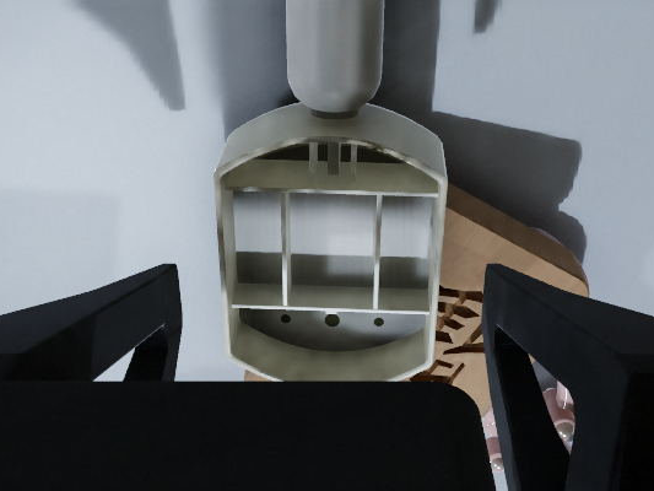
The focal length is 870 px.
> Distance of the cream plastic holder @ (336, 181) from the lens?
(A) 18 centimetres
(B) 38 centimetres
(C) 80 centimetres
(A) 18 centimetres
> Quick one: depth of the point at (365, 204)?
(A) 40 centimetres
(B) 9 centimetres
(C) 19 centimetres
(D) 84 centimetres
(C) 19 centimetres
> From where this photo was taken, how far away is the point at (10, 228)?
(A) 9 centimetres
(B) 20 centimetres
(B) 20 centimetres
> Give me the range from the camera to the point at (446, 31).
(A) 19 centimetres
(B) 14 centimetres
(A) 19 centimetres
